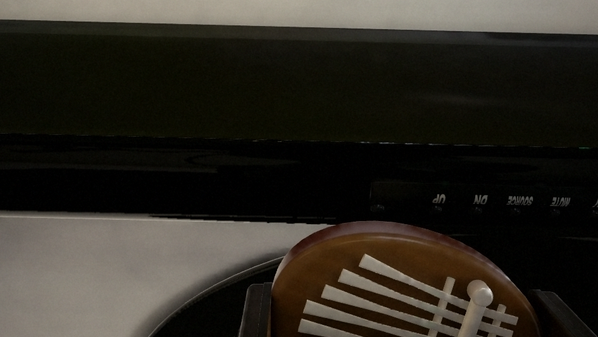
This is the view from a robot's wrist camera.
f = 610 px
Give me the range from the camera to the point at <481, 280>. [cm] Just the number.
14.7

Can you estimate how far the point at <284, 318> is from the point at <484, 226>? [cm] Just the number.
9.5

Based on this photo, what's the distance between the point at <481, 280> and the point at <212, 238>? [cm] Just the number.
17.2

